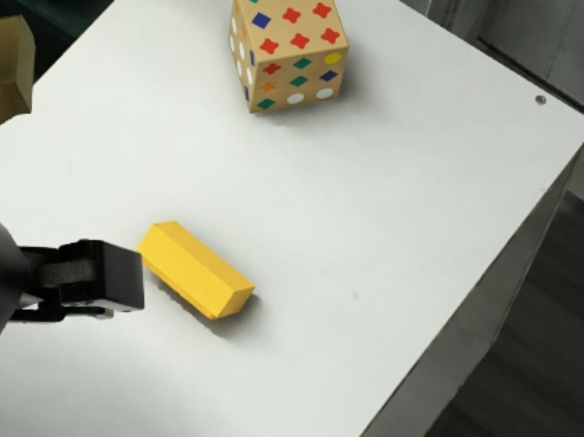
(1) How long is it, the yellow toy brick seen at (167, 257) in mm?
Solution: roughly 70 mm
